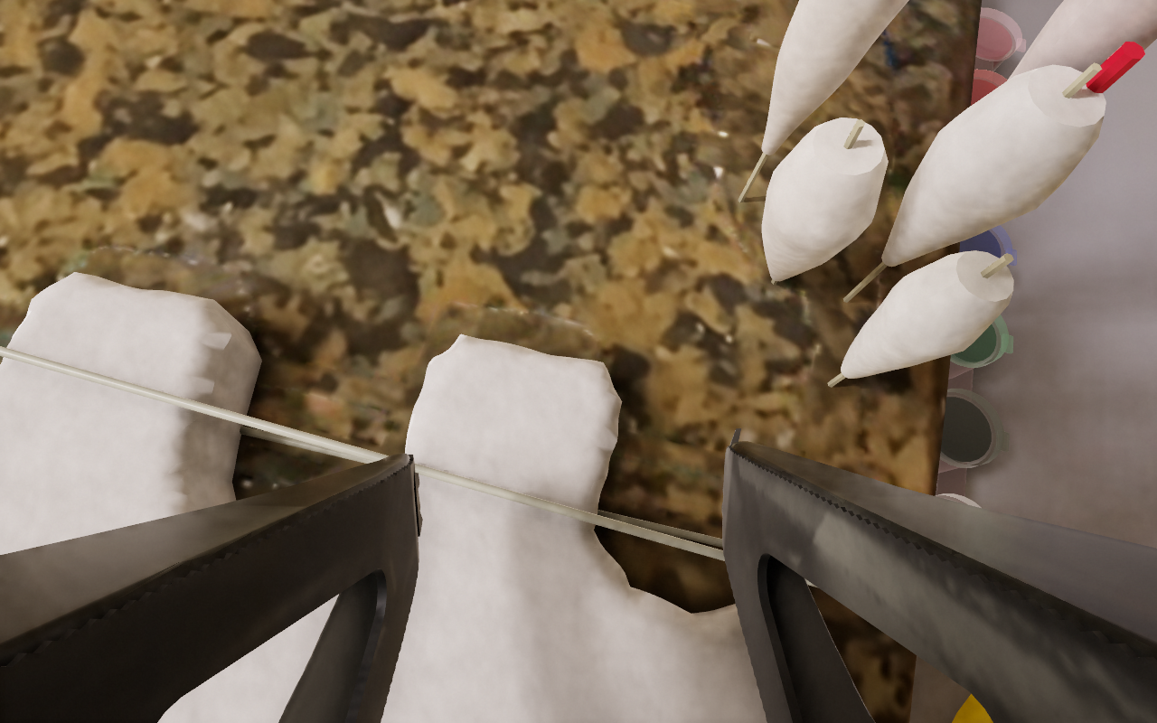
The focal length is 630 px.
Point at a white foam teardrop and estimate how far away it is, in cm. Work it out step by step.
Location: (964, 295)
Edges: (906, 274), (931, 359)
Span in pixels = sqrt((931 - 906)^2 + (359 - 274)^2) = 89 px
True span ≈ 1.5 cm
Distance from the camera = focal length * true span / span in pixels = 630 * 1.5 / 89 = 10.6 cm
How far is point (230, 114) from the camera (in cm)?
16.7
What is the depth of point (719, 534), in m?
0.136
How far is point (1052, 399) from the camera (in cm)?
20.8
